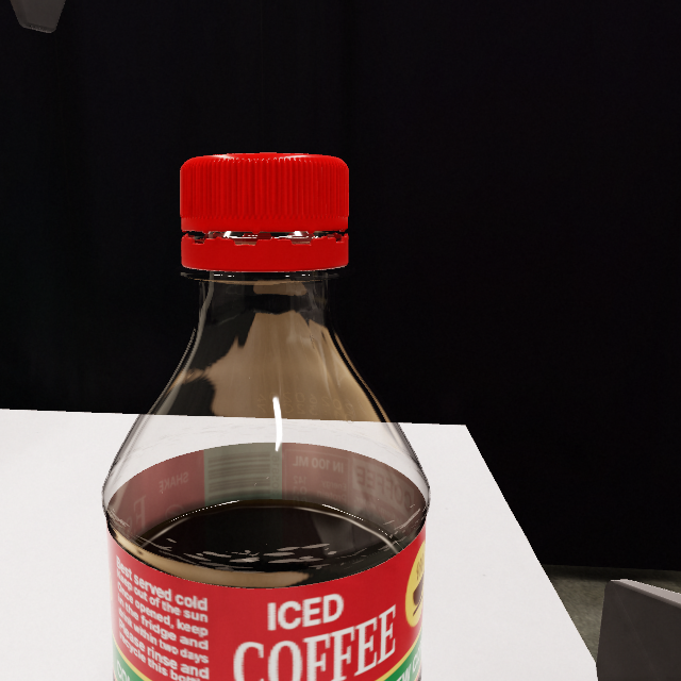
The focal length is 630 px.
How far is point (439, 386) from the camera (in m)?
1.366
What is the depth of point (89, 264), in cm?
114.5
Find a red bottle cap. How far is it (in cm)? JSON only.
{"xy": [296, 179], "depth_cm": 9.9}
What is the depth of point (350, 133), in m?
1.347
